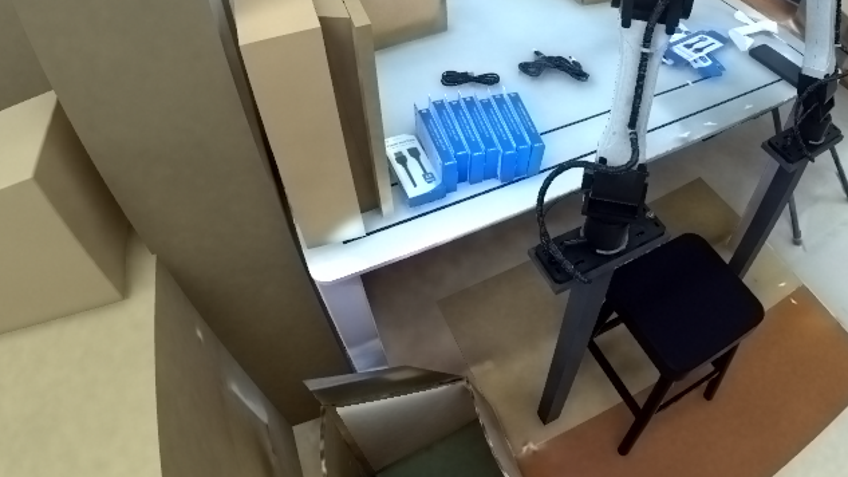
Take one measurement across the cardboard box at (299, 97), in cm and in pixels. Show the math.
True span ≈ 9.3 cm
Edges: (258, 107), (333, 89)
Span in the image = sqrt((333 - 258)^2 + (107 - 89)^2) = 77 px
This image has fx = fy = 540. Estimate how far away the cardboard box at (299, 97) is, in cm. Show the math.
Depth = focal length * true span / span in the image = 540 * 9.3 / 77 = 65.2 cm
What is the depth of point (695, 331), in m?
0.978
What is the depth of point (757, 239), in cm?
110.0
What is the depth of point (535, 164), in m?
0.879
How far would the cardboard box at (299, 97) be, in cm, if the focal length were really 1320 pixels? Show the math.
Depth = focal length * true span / span in the image = 1320 * 9.3 / 77 = 159.4 cm
